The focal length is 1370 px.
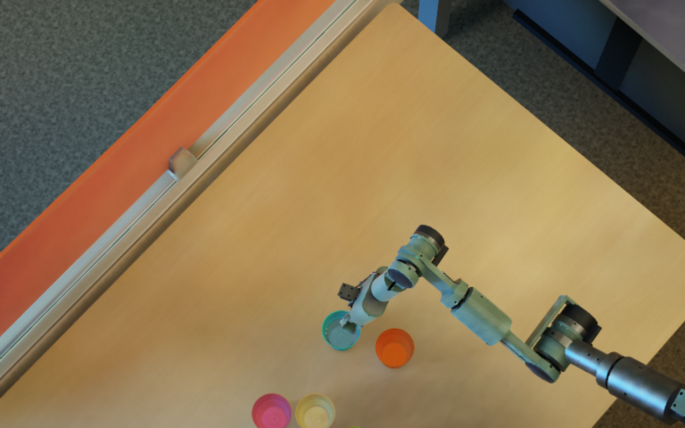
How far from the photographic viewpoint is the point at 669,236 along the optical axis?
9.278ft

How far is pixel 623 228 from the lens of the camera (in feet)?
9.30

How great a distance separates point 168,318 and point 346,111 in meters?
0.58

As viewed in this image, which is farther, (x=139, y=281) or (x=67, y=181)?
(x=67, y=181)

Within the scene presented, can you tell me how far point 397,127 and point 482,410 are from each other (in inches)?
24.45

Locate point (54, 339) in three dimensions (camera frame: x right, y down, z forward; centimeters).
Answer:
(-59.9, 26.1, 286.0)

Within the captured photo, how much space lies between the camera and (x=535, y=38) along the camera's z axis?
12.344 feet

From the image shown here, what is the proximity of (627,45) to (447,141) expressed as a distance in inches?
30.53

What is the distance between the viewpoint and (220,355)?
277.0 cm

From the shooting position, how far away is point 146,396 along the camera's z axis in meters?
2.75

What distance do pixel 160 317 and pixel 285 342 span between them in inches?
10.25

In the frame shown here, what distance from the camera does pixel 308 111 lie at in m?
2.92

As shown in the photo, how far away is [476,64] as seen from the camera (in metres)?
3.74

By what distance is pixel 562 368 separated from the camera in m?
2.44

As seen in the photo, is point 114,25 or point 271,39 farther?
point 114,25

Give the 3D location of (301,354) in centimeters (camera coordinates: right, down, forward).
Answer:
(-8.4, 28.3, 276.8)
